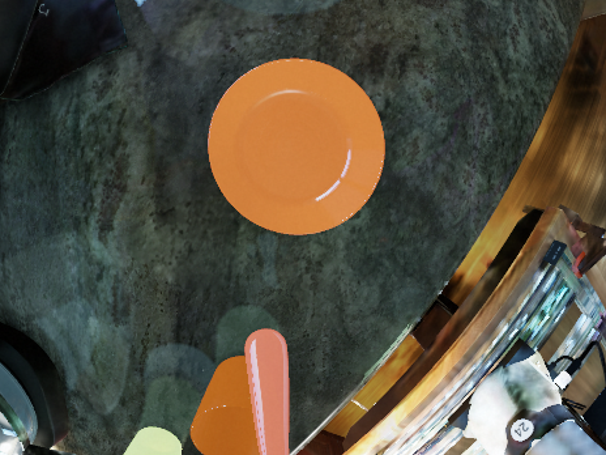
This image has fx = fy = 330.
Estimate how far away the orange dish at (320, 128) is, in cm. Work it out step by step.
Physical size: about 12.2 cm
Edges: (207, 146), (385, 146)
Size in pixels = 385 - 207 = 178 px
Distance from the camera = focal length * physical size / size in pixels = 330 * 12.2 / 178 = 22.6 cm
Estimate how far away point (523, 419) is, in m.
0.317
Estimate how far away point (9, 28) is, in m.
0.165
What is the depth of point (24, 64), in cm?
21.8
